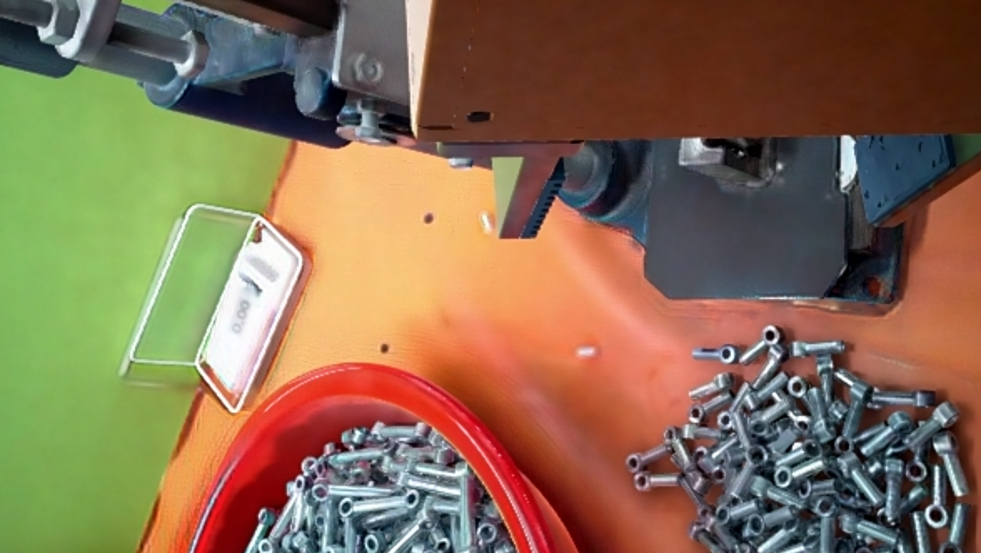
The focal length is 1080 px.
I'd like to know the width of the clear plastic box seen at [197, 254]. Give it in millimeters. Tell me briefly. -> Around 106 mm across.
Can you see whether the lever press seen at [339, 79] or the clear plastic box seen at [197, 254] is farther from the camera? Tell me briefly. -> I think the clear plastic box.
